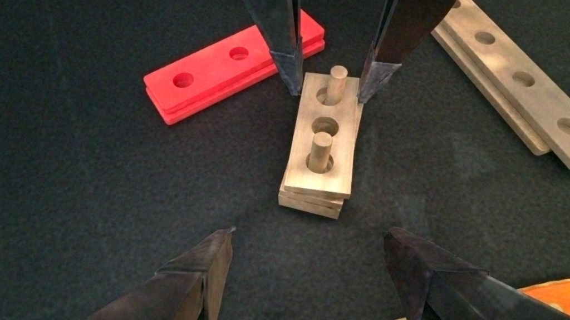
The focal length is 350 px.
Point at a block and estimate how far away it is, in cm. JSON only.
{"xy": [234, 89], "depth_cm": 20.1}
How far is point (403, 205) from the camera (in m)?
0.170
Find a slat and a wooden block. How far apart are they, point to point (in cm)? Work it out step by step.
Slat: at (343, 152), depth ≈ 16.0 cm
Wooden block: at (496, 57), depth ≈ 20.7 cm
Offset in the image plane ≈ 11.3 cm
Depth offset = 20.7 - 16.0 = 4.7 cm
Distance = √(offset in the image plane² + depth offset²) = √(11.3² + 4.7²) = 12.2 cm
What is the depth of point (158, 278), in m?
0.081
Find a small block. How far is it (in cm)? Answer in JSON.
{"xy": [318, 152], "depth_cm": 14.4}
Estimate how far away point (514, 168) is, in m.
0.181
